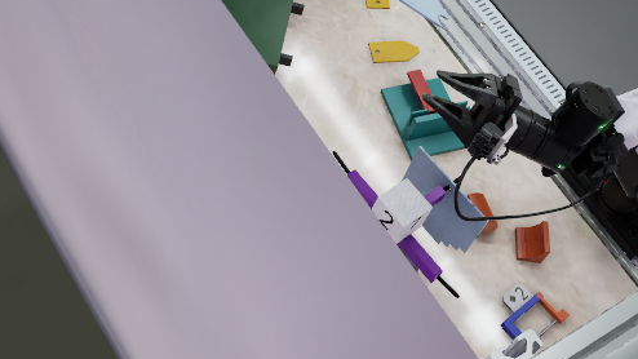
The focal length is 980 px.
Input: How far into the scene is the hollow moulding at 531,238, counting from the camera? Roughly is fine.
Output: Somewhere near 1.5 m.
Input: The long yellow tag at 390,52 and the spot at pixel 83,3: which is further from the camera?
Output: The long yellow tag at 390,52, by depth.
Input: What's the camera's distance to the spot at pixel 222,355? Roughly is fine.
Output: Its depth is about 0.9 m.
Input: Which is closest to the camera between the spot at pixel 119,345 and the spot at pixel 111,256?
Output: The spot at pixel 111,256.
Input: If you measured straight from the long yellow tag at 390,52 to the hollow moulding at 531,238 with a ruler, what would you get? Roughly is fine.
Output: Around 0.4 m.
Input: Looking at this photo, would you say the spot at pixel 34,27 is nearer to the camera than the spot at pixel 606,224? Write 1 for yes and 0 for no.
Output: 1
